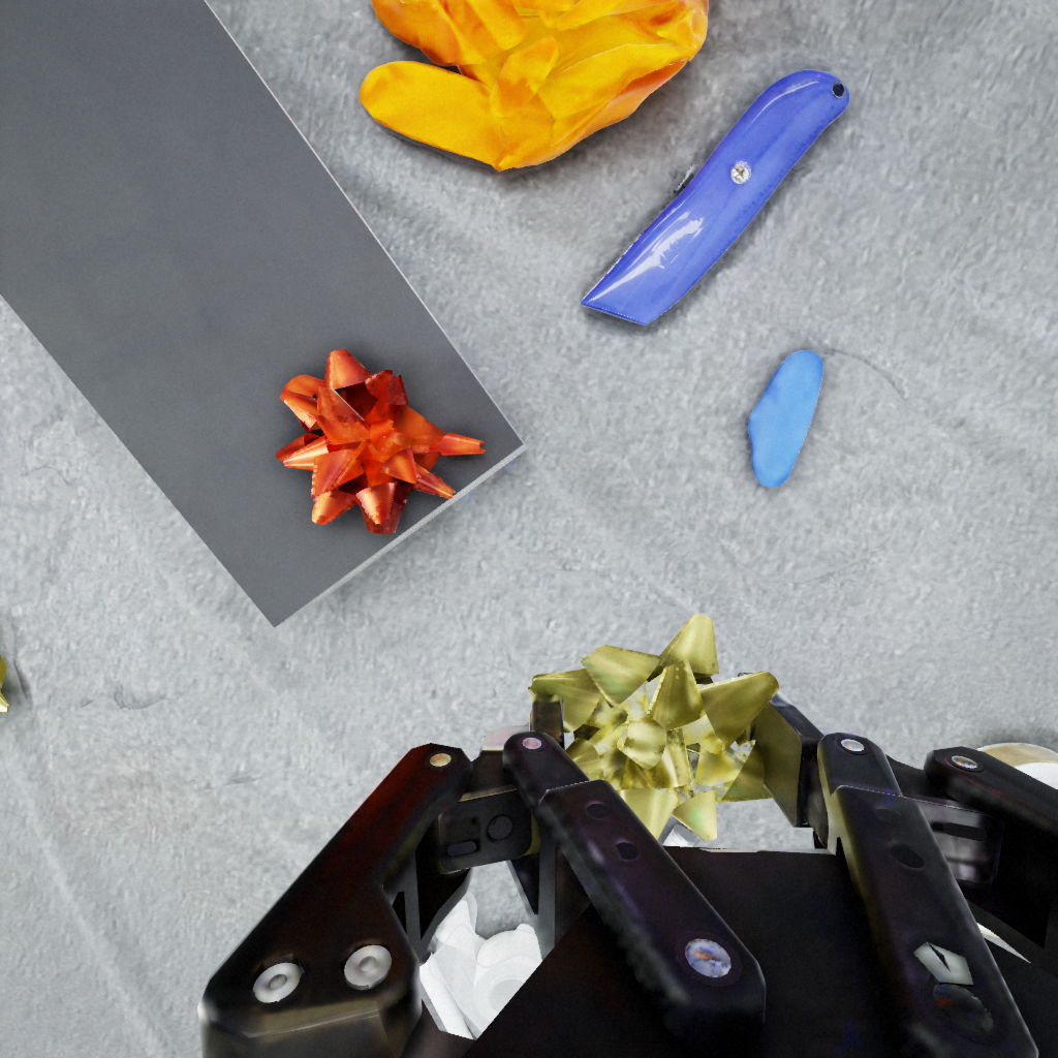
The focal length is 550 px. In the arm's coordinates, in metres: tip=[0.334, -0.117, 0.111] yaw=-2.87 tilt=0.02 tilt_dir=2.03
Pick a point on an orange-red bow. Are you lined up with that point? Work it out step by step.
Orange-red bow: at (366, 424)
Spot straight below the gripper: (600, 591)
Error right in the picture ≈ -0.097 m
Error up in the picture ≈ 0.083 m
Picture right, in the arm's axes = (cos(yaw), sin(yaw)) = (cos(-2.87), sin(-2.87)) = (-0.963, -0.268)
Picture up, in the arm's axes = (-sin(yaw), cos(yaw)) = (0.268, -0.963)
Move = error right × picture right + error up × picture up = -0.097 × (-0.963, -0.268) + 0.083 × (0.268, -0.963) = (0.116, -0.054) m
New position = tip + move = (0.334, -0.117) + (0.116, -0.054) = (0.450, -0.171) m
Distance to move = √(0.116² + (-0.054)²) = 0.128 m
Lined up (within 0.02 m)? 0.128 ≥ 0.02, so no
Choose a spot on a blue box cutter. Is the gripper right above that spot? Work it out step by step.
Blue box cutter: at (710, 230)
Spot straight below the gripper: (600, 591)
Error right in the picture ≈ 0.044 m
Error up in the picture ≈ 0.169 m
Picture right, in the arm's axes = (cos(yaw), sin(yaw)) = (cos(-2.87), sin(-2.87)) = (-0.963, -0.268)
Picture up, in the arm's axes = (-sin(yaw), cos(yaw)) = (0.268, -0.963)
Move = error right × picture right + error up × picture up = 0.044 × (-0.963, -0.268) + 0.169 × (0.268, -0.963) = (0.003, -0.175) m
New position = tip + move = (0.334, -0.117) + (0.003, -0.175) = (0.337, -0.292) m
Distance to move = √(0.003² + (-0.175)²) = 0.175 m
Lined up (within 0.02 m)? 0.175 ≥ 0.02, so no
